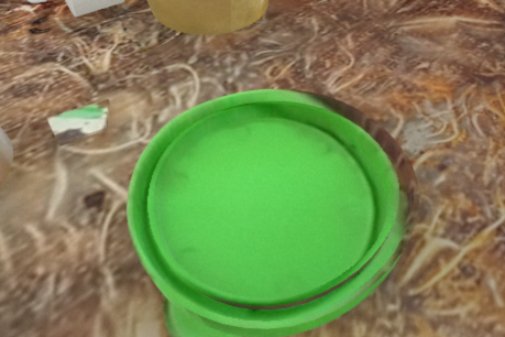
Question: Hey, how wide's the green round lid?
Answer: approximately 80 millimeters

